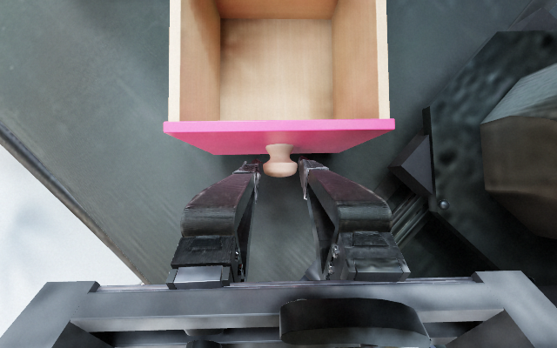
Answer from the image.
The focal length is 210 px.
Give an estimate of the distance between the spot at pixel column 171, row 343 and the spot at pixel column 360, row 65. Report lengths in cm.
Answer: 16 cm
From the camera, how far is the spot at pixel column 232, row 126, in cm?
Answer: 10 cm
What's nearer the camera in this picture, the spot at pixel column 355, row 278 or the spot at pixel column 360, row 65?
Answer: The spot at pixel column 355, row 278
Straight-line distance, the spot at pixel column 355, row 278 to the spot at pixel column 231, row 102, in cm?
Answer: 17 cm
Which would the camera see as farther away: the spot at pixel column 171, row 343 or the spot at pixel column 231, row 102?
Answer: The spot at pixel column 231, row 102
